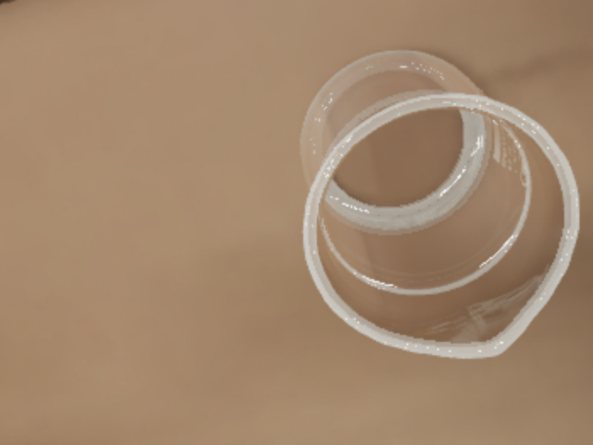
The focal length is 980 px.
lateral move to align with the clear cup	3.0 centimeters right
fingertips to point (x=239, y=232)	10.2 centimeters
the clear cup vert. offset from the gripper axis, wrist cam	0.7 centimeters up
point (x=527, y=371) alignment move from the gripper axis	7.0 centimeters right and 4.2 centimeters down
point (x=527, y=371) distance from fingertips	13.0 centimeters
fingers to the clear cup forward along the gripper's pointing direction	5.9 centimeters
